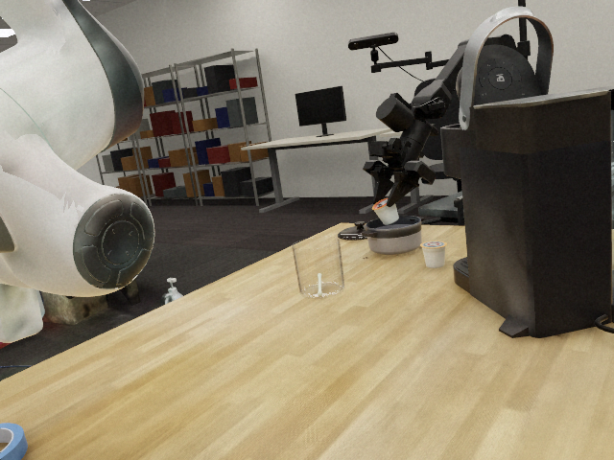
Taking 630 millimetres as the threshold, is the clear container located at (x=313, y=252) beyond it from the camera?

Yes

How far is pixel (x=459, y=172) from where the picture was taken?

The depth of pixel (x=459, y=172) is 809 millimetres.

Depth estimate for the black coffee maker located at (x=549, y=278), please.

Along the camera's viewing axis, the black coffee maker located at (x=549, y=278) is 659 millimetres out.

Which one's nearer, pixel (x=385, y=42) or the coffee capsule located at (x=387, y=212)?

Of pixel (x=385, y=42) and the coffee capsule located at (x=387, y=212), nearest the camera position is the coffee capsule located at (x=387, y=212).

the depth at the grey round pot located at (x=405, y=231)?

From the look of it, the grey round pot located at (x=405, y=231) is 1104 millimetres from the camera.

Pixel (x=527, y=350) is how far from the camera?

Pixel (x=527, y=350) lies at roughly 656 millimetres from the camera.

how far away is the black coffee maker located at (x=549, y=278) from the clear container located at (x=313, y=252)

As the crow flies, the clear container located at (x=313, y=252) to the black coffee maker located at (x=549, y=278) is 389 millimetres.

